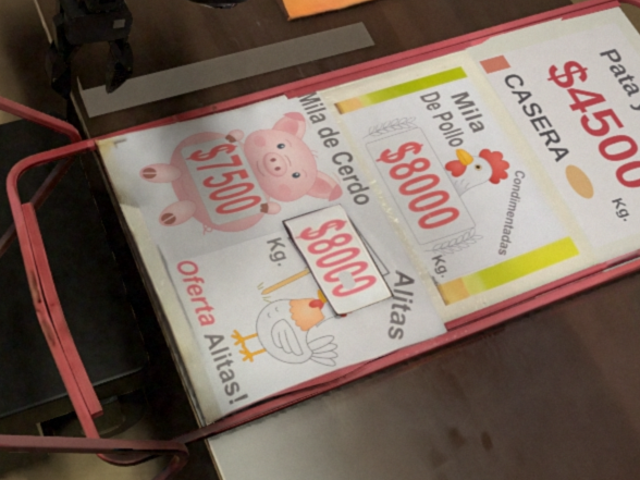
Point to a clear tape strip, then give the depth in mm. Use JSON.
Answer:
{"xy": [105, 103], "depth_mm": 1452}

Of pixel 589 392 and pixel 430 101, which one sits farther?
pixel 430 101

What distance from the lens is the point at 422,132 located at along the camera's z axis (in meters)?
1.454

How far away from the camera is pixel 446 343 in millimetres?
1296

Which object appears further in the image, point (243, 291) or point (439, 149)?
point (439, 149)

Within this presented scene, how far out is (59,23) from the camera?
51.04 inches

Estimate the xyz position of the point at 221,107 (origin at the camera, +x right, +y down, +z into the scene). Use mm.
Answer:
(-137, -186, 1452)

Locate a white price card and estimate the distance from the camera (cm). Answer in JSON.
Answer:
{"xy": [316, 241], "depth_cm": 134.0}

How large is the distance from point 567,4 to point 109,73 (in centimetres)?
73.6

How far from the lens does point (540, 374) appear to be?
129.9cm

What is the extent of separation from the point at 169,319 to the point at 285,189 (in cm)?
24.0

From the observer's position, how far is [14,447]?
982 mm

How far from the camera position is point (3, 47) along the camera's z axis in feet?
8.068

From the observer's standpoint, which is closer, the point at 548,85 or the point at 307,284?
the point at 307,284

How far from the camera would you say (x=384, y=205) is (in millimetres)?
1389

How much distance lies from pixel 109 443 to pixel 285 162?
479mm

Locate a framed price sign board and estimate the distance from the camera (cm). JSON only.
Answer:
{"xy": [635, 176], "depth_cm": 145.3}

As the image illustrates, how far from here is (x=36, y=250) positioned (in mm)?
1317

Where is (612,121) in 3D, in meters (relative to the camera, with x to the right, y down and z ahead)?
(0.434, -0.176, 1.502)

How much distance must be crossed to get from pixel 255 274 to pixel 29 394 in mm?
623
